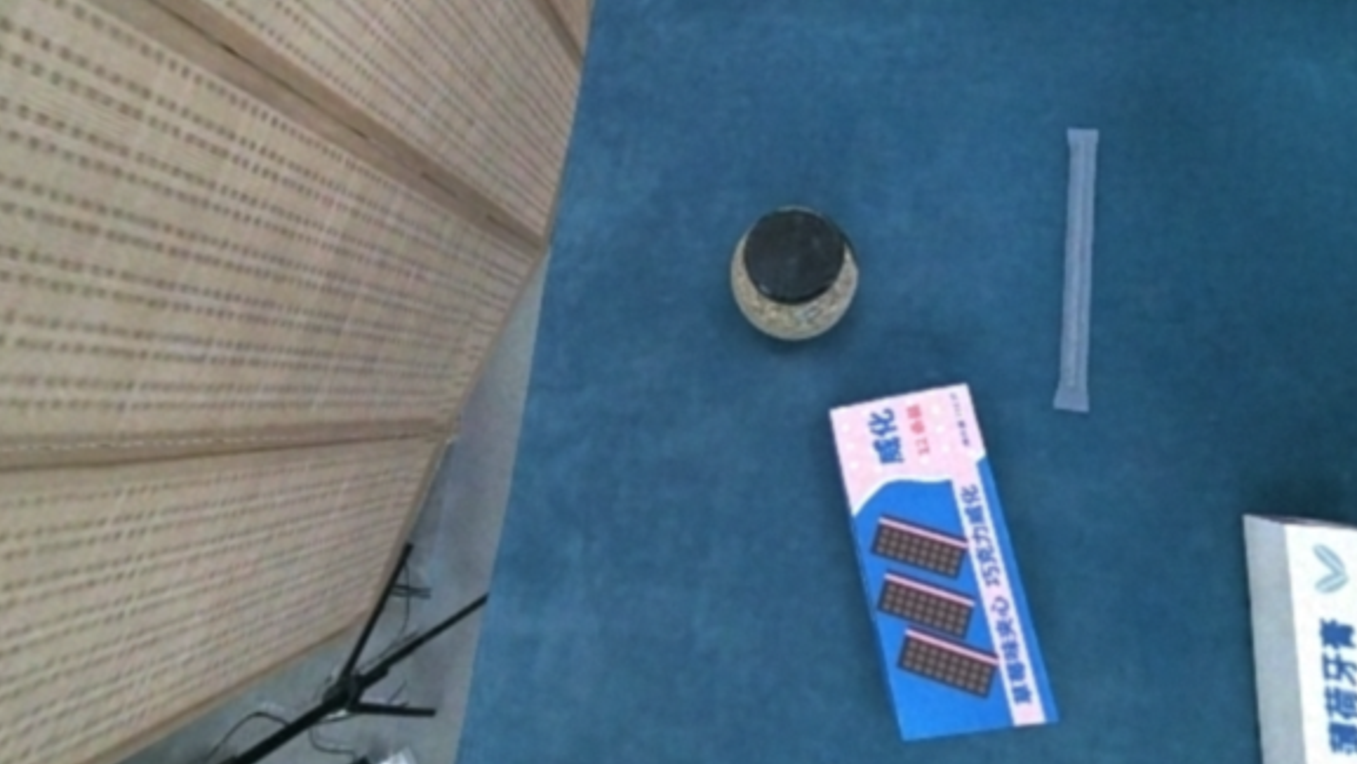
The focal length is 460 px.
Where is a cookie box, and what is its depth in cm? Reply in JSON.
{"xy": [951, 673], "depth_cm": 29.7}
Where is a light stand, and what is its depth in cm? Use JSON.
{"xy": [349, 687], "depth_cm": 86.5}
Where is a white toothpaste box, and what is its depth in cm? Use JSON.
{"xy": [1341, 694], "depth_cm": 28.3}
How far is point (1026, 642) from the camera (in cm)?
29.5
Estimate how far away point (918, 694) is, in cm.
29.8
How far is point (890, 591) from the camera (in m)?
0.31
